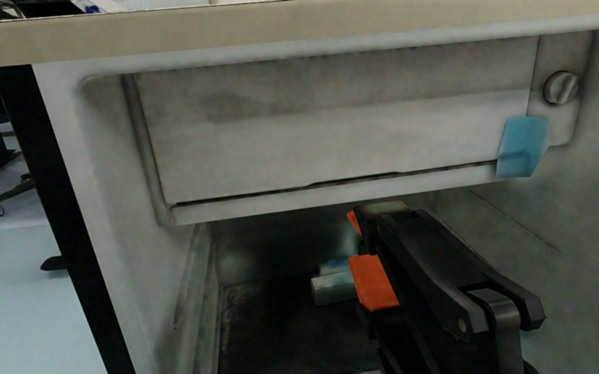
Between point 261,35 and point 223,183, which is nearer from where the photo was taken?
point 261,35

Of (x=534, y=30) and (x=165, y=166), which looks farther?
(x=165, y=166)

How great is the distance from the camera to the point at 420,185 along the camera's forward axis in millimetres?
360

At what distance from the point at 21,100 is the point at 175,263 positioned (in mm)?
216

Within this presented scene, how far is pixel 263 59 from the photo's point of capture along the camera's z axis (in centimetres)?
20.9

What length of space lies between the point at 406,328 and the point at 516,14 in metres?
0.20

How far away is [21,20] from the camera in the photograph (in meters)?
0.18

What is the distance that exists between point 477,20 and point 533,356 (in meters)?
0.43

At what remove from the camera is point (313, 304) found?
60.6 cm

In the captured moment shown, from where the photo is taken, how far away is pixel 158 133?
0.29m

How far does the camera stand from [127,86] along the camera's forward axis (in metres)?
0.28

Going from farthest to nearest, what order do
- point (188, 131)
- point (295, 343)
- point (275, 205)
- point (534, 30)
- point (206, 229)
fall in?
point (206, 229) → point (295, 343) → point (275, 205) → point (188, 131) → point (534, 30)

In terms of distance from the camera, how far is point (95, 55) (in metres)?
0.19

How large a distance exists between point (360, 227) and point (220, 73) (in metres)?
0.15

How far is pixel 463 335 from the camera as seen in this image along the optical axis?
134 millimetres

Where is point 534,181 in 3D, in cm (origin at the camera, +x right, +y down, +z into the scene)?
(26.0, -0.6, 41.6)

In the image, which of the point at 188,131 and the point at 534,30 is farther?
the point at 188,131

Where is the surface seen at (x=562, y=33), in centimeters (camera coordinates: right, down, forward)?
(22.3, -13.0, 32.0)

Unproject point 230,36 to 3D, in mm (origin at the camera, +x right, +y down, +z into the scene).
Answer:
(-36, -80, 200)

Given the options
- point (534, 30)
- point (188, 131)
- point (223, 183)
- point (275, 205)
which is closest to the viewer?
point (534, 30)

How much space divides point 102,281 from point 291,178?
0.16 m

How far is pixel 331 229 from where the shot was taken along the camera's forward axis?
665mm

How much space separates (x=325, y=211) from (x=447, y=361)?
491 mm
